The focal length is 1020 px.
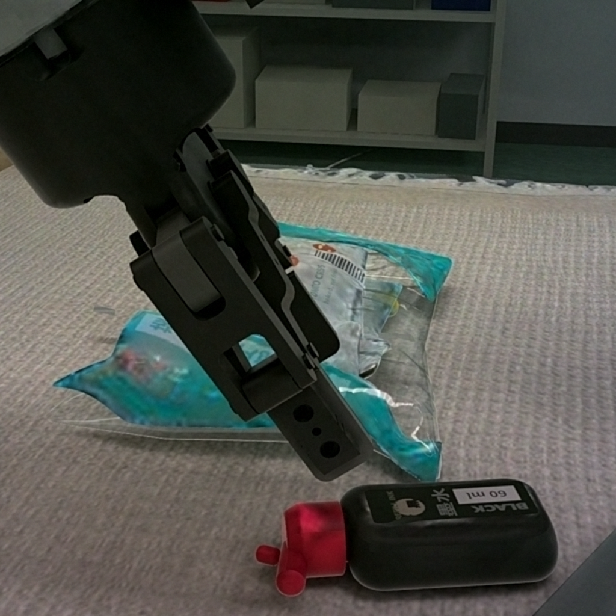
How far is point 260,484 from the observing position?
461mm

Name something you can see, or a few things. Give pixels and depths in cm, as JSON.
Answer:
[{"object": "black bottle", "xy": [485, 552], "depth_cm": 38.1}]

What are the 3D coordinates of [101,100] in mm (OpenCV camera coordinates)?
(-58, -58, 287)

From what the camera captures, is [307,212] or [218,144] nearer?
[218,144]

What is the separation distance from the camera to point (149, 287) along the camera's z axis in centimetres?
27.7

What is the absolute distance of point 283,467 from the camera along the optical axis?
47.4cm

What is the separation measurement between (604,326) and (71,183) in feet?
1.342

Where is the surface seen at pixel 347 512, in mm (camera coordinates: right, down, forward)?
(15, 80, 400)

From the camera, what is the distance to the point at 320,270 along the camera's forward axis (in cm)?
55.5

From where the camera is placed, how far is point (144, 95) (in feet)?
0.952

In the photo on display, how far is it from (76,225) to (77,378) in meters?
0.324

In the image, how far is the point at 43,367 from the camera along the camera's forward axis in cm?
56.5

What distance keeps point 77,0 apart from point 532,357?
1.242 feet

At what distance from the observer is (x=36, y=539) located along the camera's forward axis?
0.423 metres

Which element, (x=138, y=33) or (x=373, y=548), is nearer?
(x=138, y=33)

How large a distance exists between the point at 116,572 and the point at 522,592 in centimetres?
15.9

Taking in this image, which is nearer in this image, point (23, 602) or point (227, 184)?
point (227, 184)

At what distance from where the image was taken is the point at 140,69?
0.288 meters
